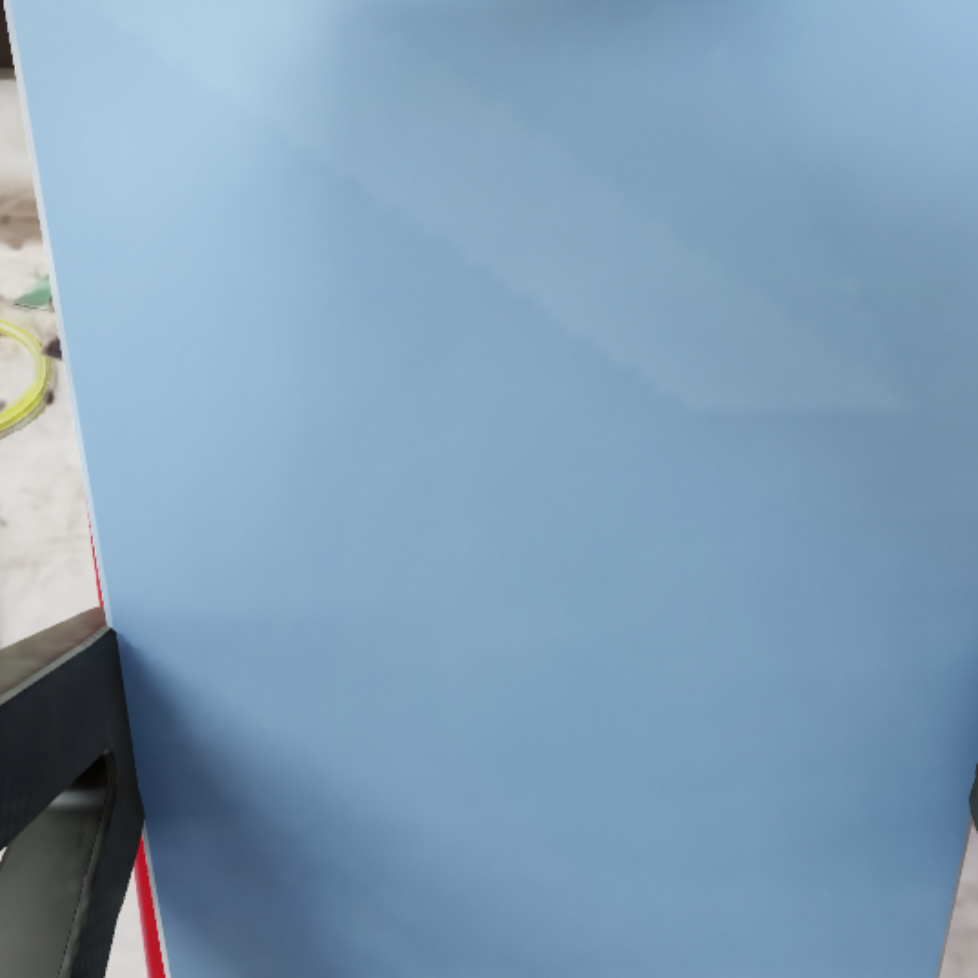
> Would moving the gripper 20 centimetres in its pointing direction leave it still before the yellow rubber band at (42, 362)?
A) Yes
B) No
B
> Tell me if the yellow rubber band at (42, 362) is further right than the fingers.
A) Yes
B) No
B
